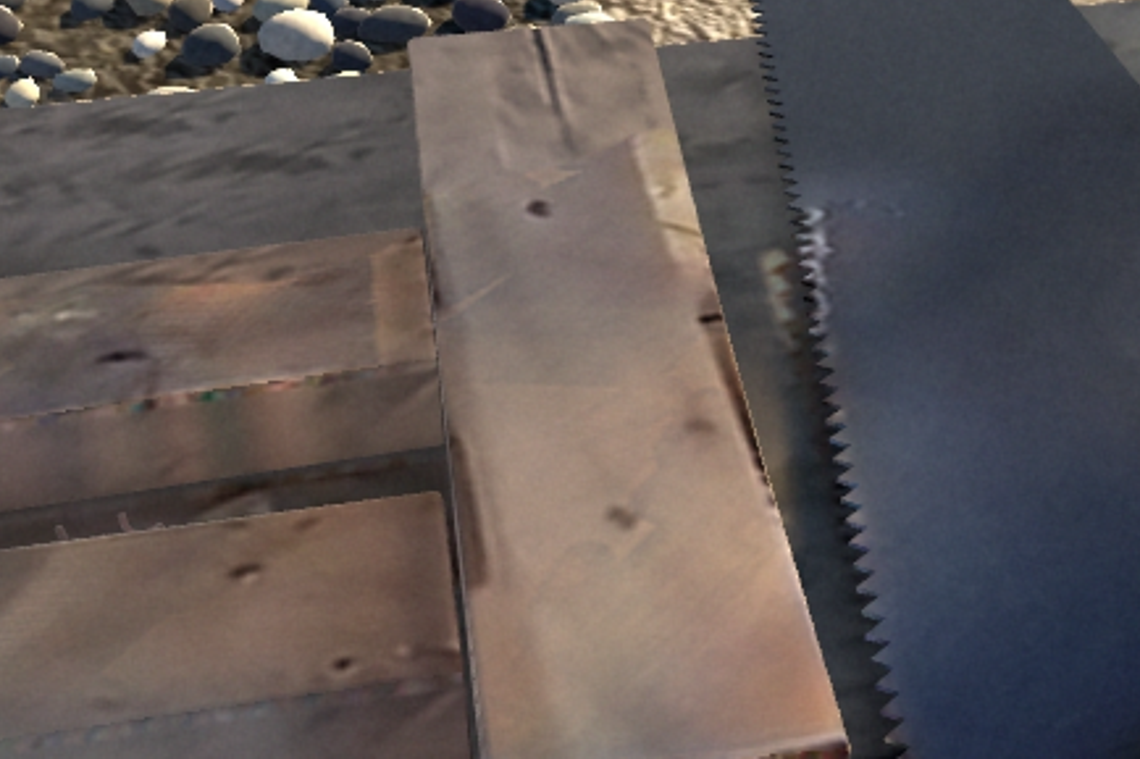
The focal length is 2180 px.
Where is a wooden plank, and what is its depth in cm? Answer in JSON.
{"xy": [665, 652], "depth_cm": 30.4}
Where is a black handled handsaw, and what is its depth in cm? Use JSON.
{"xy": [1041, 432], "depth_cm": 37.3}
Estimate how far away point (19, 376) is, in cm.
36.0
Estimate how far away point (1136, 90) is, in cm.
47.2
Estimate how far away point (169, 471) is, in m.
0.366
